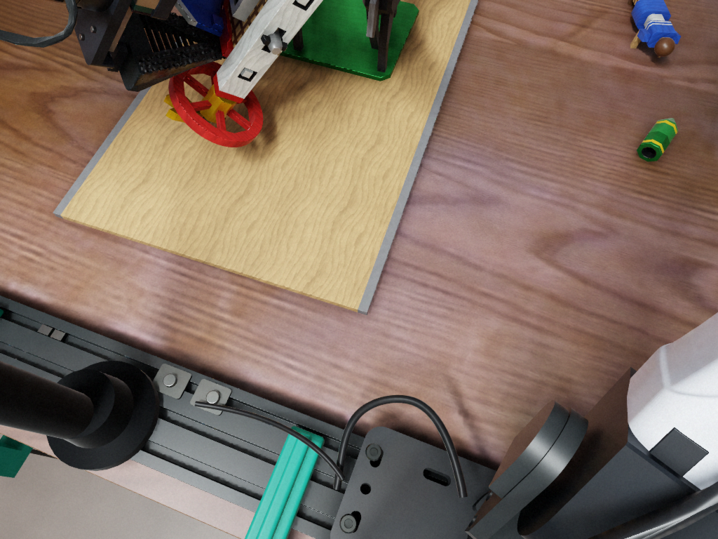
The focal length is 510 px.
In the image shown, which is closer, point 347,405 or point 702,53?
point 347,405

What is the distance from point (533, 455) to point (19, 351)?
0.32 m

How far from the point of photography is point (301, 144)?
0.42 metres

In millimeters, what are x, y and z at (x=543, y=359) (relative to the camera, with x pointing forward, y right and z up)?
(349, 126, -61)

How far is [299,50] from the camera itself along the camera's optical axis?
46.5cm

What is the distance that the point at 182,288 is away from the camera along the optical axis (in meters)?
0.37

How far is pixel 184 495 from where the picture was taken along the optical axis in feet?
1.02

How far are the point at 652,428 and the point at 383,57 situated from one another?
0.37 m

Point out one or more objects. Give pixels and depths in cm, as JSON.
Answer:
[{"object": "long rectangular beam", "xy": [288, 15], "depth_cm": 31.3}, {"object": "red wheel", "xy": [210, 105], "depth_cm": 37.2}, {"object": "green pointed cylinder", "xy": [650, 149], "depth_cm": 42.5}]

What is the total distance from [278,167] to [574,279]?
243 mm

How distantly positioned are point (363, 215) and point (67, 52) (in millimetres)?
331

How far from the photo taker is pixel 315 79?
0.46 metres

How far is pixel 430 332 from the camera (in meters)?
0.36

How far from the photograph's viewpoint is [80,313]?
36.2cm

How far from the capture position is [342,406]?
334 mm

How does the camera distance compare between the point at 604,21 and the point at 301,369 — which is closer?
the point at 301,369

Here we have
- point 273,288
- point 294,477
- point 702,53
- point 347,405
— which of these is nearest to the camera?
point 294,477

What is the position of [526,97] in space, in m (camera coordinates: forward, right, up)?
(0.457, 0.150, 0.154)
